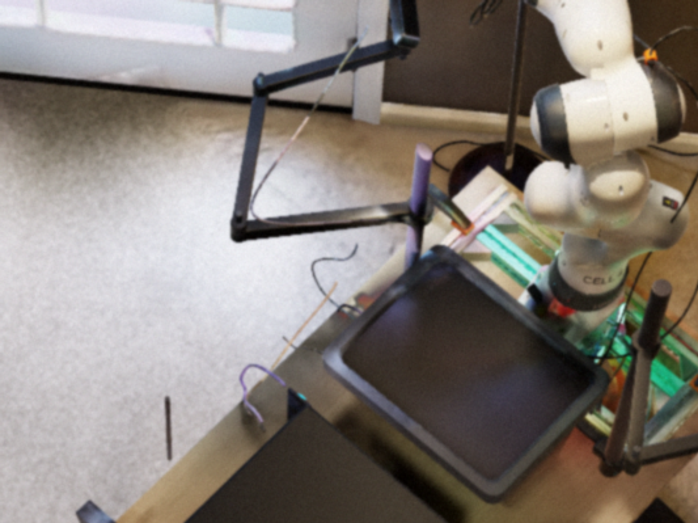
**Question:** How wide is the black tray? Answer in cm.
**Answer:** ~37 cm.

